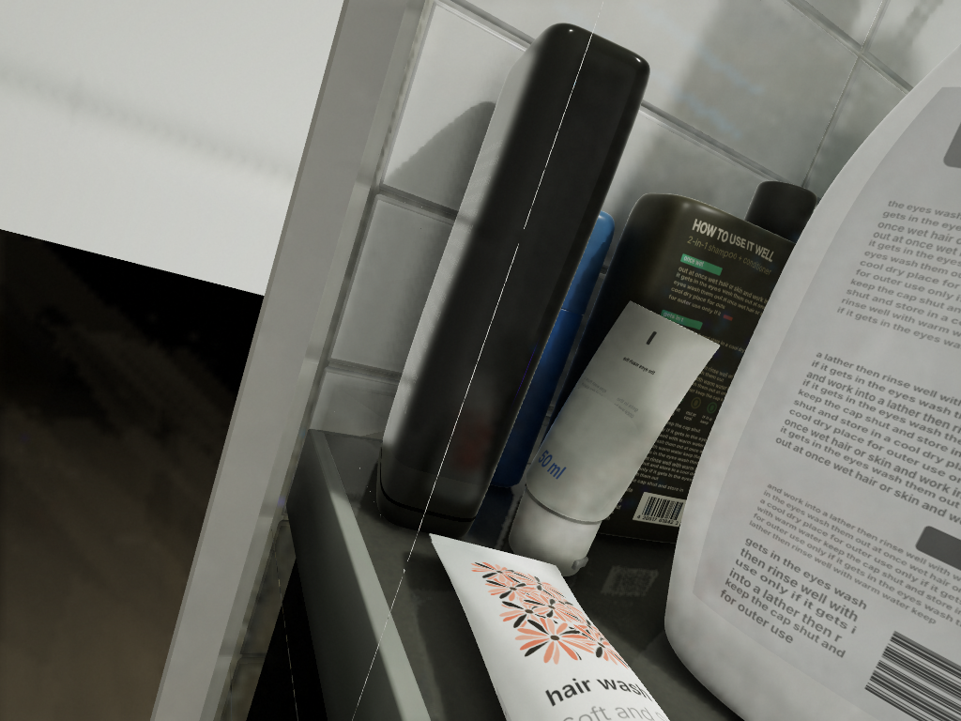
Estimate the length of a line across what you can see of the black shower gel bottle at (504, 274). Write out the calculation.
Actual size ≈ 16.2 cm
Opposite edges: (409, 529), (595, 33)
Size in the image = √((595 − 409)² + (529 − 33)²) = 530 px
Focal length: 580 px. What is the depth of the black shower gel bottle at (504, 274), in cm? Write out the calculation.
Distance from the camera = focal length × actual size ÷ size in the image = 580 × 16.2 ÷ 530 = 17.7 cm
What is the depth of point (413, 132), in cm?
22.7
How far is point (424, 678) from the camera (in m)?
0.134
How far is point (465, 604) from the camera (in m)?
0.143
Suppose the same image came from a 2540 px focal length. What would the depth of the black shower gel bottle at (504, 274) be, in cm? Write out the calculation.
Distance from the camera = focal length × actual size ÷ size in the image = 2540 × 16.2 ÷ 530 = 77.6 cm
